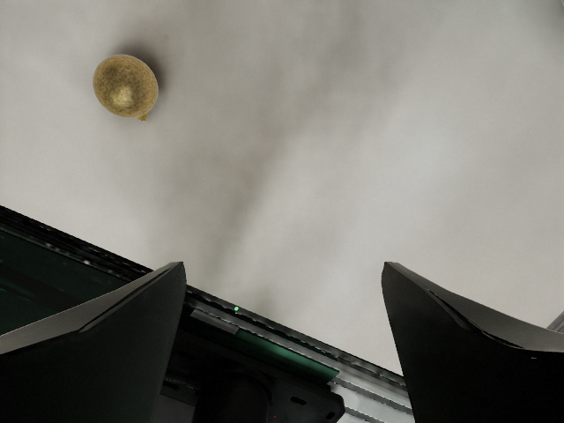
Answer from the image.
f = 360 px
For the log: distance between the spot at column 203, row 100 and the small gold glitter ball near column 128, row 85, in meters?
about 0.053 meters
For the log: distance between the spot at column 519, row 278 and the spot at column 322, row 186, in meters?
about 0.193 meters
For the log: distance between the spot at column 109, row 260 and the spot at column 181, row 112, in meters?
about 0.157 meters
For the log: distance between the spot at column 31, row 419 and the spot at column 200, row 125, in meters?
about 0.221 meters
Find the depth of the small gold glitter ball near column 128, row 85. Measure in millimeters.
about 215 millimeters
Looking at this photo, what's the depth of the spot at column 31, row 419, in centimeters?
about 6.3 centimeters
